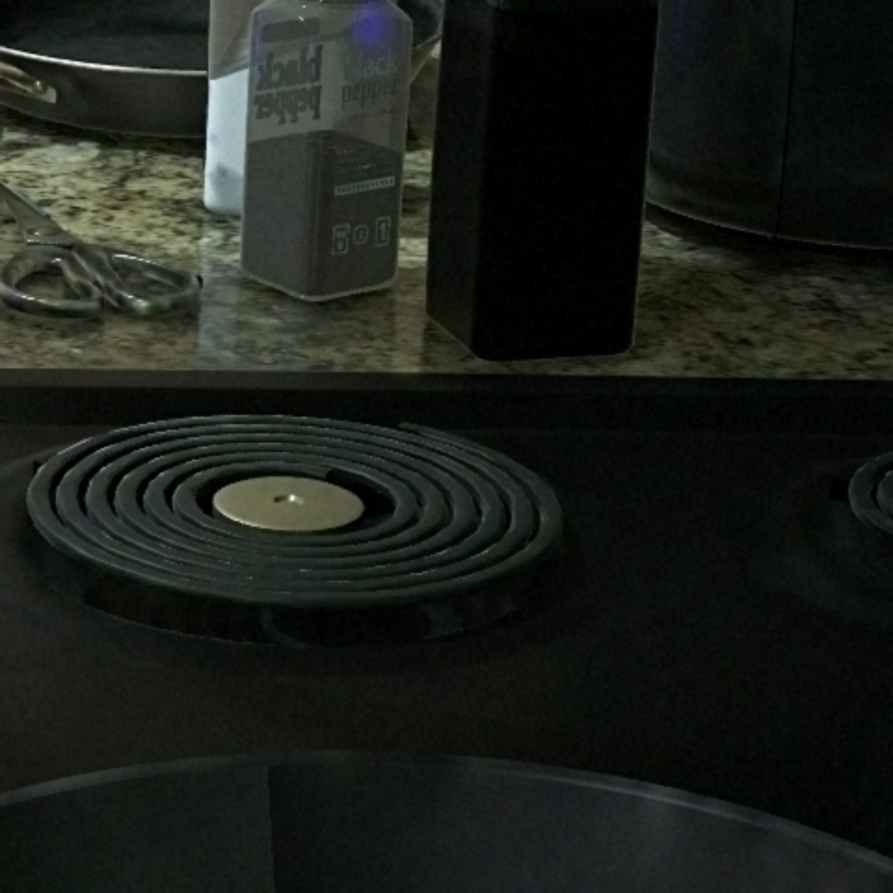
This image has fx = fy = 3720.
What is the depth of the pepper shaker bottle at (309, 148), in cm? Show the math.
Real size ≈ 6.9 cm
Opposite edges: (245, 145), (405, 153)
Size in pixels = sqrt((405 - 245)^2 + (153 - 145)^2) = 160 px
Distance from the camera = focal length * real size / size in pixels = 3720 * 6.9 / 160 = 160.4 cm
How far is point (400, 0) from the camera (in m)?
2.00
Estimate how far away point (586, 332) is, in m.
1.55
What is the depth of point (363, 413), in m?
1.32
